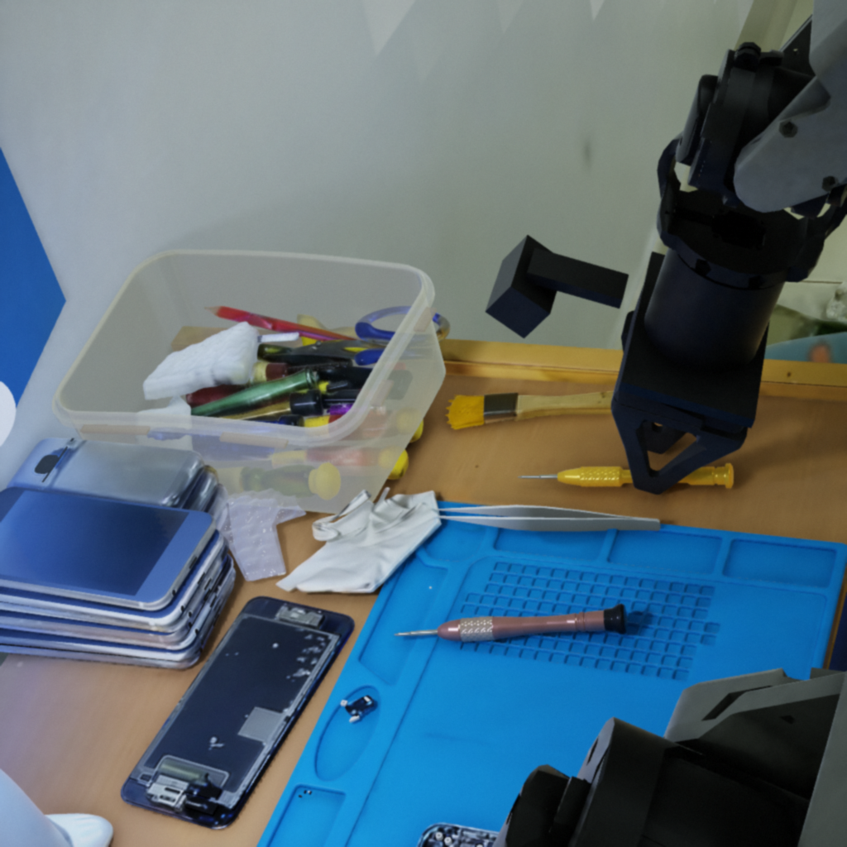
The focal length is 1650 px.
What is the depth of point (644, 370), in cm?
78.7
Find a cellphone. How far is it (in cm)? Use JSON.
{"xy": [89, 528], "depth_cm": 86.4}
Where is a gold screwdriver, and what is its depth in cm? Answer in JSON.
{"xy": [600, 474], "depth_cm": 88.0}
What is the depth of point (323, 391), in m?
0.965
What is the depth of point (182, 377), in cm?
97.2
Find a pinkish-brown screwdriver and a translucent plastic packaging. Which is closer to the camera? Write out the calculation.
Pinkish-brown screwdriver: pixel (479, 629), depth ≈ 81.0 cm
Translucent plastic packaging: pixel (260, 519), depth ≈ 90.8 cm
Comparison: 81.0 < 90.8
Closer to the camera: pinkish-brown screwdriver
